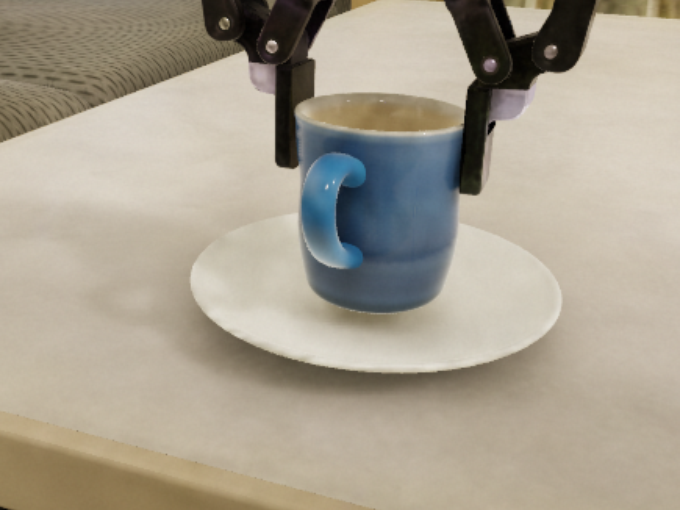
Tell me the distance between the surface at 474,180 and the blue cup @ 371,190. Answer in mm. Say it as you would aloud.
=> Thirty-six millimetres.
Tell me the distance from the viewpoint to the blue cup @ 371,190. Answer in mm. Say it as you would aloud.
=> Two hundred eighty-two millimetres.
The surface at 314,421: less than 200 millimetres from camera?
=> No.
